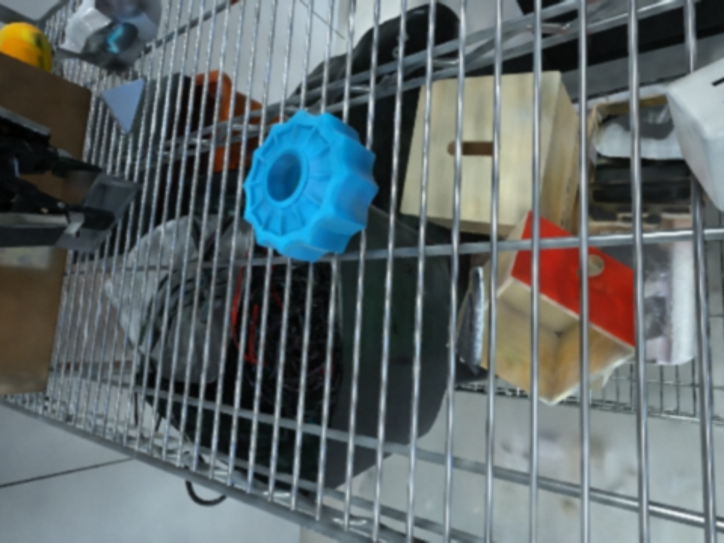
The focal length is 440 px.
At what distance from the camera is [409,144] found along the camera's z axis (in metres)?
0.624

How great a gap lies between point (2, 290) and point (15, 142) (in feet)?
0.513

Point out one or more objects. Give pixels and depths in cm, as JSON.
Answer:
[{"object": "blue scalloped wheel", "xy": [306, 177], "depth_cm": 23.2}]

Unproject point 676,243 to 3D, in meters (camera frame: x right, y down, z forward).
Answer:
(0.378, -0.034, 0.493)

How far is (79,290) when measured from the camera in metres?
0.786

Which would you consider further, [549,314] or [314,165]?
[549,314]

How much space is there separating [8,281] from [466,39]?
48.8 centimetres

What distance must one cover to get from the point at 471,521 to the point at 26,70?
3.277ft

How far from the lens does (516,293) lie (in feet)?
1.433

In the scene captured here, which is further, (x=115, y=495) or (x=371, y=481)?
(x=371, y=481)

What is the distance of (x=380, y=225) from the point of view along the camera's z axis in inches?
17.45

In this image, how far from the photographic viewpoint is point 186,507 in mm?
919

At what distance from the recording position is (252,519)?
1.042 m

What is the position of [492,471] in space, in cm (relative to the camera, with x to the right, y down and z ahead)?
(5.8, 8.9, 19.0)

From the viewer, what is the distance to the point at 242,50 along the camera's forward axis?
1.063m

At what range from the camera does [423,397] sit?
51.2 cm

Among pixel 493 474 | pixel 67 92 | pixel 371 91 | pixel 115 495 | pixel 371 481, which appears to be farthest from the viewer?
pixel 371 481

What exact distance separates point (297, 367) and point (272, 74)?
2.883ft
